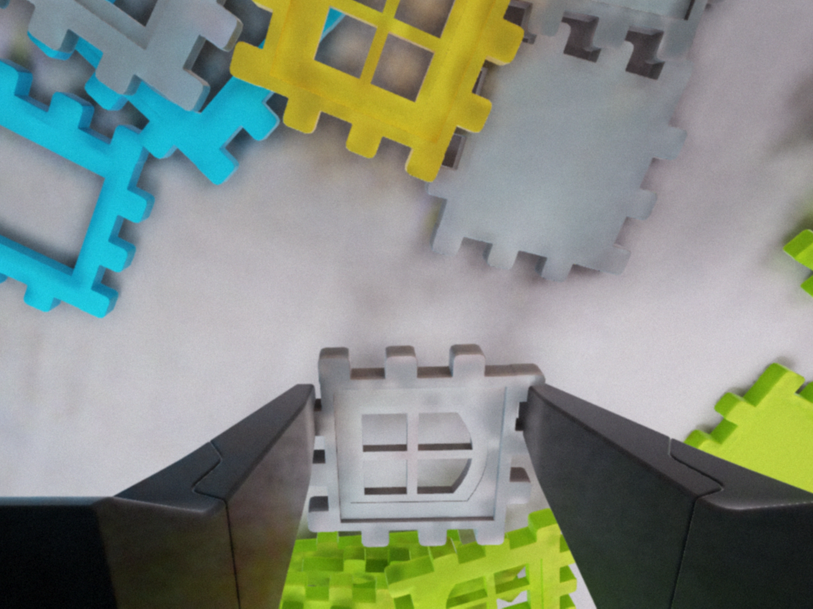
(1) Depth reading at the yellow window tile at (461,43)?
Solution: 97mm from the camera.
(2) In the wrist-mounted camera's frame, is an up or a down shift needed to point at the yellow window tile at (461,43)?
Solution: The answer is up.
(3) Should the arm shift up or down, in the image from its camera, to be aimed at the blue frame tile at (35,122)?
Solution: Up.
(4) How much more forward travel do the fingers need to be level with the blue frame tile at (35,122)?
Solution: 14mm or so.
(5) does the tool need to go right to center on the blue frame tile at (35,122)
Solution: no
(6) To get my fingers lined up with the yellow window tile at (461,43), which way and how far do I move sideways?
Solution: Best guess: 9mm to the right.
